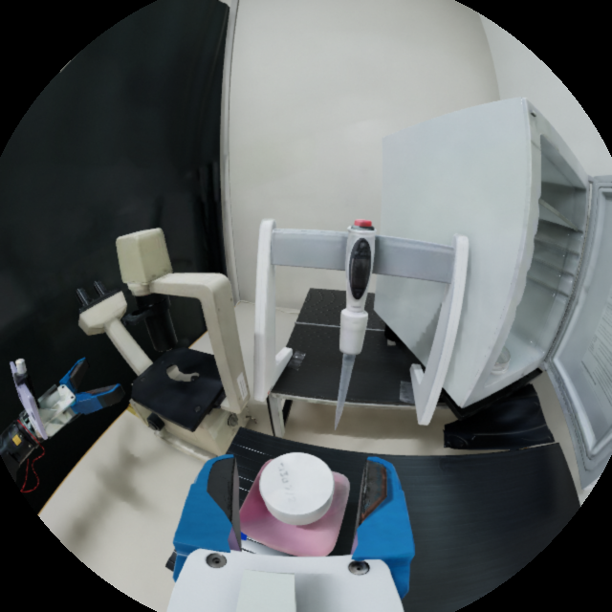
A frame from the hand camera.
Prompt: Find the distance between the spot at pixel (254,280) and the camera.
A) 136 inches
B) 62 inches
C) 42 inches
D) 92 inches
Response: C

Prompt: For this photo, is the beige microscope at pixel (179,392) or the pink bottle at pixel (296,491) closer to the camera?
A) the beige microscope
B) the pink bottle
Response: B

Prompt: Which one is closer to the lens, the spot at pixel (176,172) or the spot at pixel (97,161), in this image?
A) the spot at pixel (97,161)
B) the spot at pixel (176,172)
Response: A

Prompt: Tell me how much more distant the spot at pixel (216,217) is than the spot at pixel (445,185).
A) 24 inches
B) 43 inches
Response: A

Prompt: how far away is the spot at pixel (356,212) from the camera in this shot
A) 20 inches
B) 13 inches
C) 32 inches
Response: C

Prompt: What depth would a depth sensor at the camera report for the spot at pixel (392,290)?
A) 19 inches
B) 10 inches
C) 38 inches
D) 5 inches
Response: A

